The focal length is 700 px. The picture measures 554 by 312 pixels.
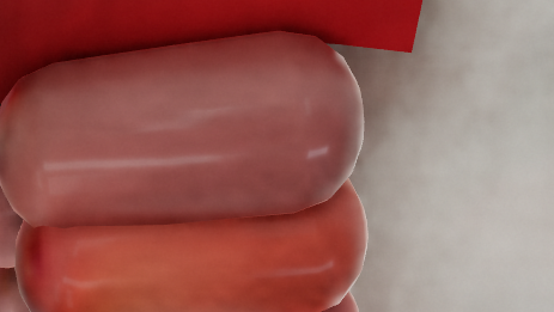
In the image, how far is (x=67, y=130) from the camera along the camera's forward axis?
0.078m

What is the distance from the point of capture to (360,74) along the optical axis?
13.0cm

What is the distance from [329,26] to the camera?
0.088m

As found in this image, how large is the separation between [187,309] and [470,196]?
0.078 meters

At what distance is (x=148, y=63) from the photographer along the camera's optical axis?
83 millimetres

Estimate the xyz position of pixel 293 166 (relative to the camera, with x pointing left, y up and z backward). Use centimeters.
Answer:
(-0.2, -0.1, -8.1)

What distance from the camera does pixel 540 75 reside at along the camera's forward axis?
0.456 ft

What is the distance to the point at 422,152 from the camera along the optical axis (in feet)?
0.461

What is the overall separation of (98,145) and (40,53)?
0.67 inches

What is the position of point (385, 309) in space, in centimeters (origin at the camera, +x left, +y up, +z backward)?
(-2.3, -3.3, -15.7)

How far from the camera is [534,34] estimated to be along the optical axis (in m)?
0.135

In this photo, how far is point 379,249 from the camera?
0.149 m

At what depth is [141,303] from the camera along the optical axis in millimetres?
86

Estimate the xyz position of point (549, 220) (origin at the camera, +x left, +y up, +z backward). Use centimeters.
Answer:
(-5.5, -1.3, -15.6)
